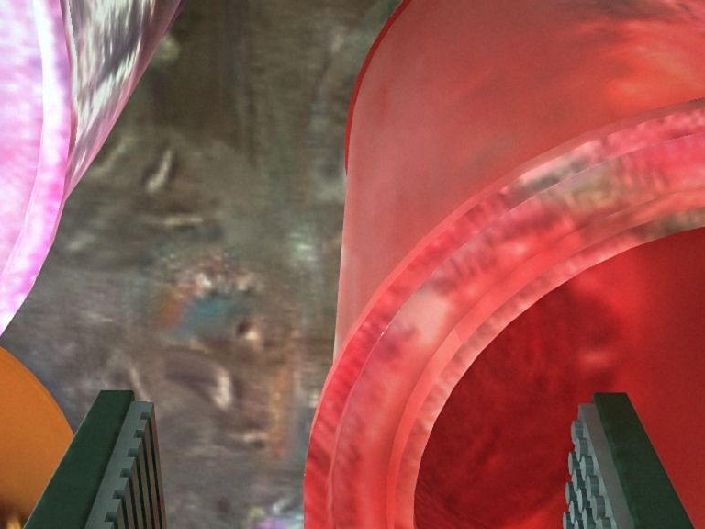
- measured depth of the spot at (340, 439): 14.3 centimetres
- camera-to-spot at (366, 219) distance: 17.2 centimetres
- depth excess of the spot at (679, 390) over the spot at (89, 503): 6.3 centimetres
